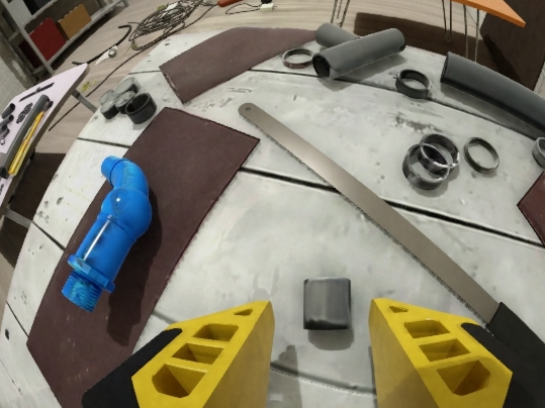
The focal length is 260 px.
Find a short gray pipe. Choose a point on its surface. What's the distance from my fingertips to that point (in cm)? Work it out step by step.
Where the fingertips would meet: pixel (321, 311), depth ≈ 9.1 cm
Short gray pipe: pixel (328, 311), depth ≈ 10.0 cm
Ahead = object depth - fingertip depth = 10.0 - 9.1 = 0.9 cm
Right of the fingertips ≈ 0.3 cm
Down from the fingertips ≈ 0.3 cm
Total distance = sqrt(ahead^2 + right^2 + down^2) = sqrt(0.9^2 + 0.3^2 + 0.3^2) = 1.0 cm
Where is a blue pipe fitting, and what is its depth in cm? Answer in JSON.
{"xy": [119, 223], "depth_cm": 11.3}
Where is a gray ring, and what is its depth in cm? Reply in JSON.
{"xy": [426, 93], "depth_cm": 17.2}
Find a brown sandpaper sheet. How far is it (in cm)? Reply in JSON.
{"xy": [204, 59], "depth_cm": 22.1}
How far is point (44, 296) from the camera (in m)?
0.124
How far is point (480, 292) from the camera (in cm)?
11.3
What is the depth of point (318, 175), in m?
0.152
